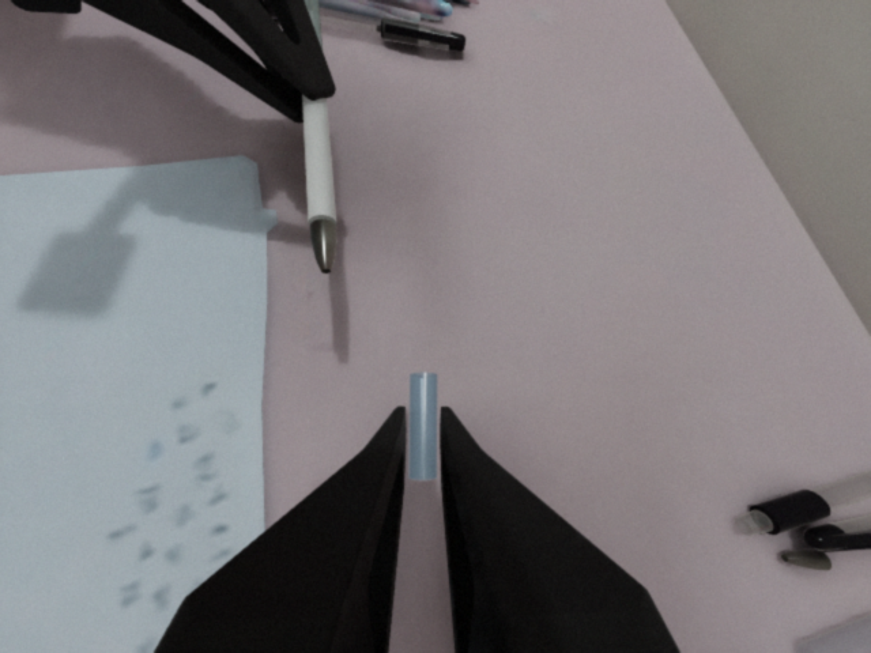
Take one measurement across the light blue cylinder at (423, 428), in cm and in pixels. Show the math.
True span ≈ 3.3 cm
Opposite edges: (423, 371), (423, 480)
Span in pixels = 480 − 371 = 109 px
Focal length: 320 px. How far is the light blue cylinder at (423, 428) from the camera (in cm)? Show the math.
Distance = focal length × true span / span in pixels = 320 × 3.3 / 109 = 9.7 cm
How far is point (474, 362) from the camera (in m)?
0.167
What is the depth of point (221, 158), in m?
0.194
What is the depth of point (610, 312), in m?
0.182
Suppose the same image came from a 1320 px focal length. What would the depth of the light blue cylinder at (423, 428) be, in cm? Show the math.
Distance = focal length × true span / span in pixels = 1320 × 3.3 / 109 = 40.0 cm
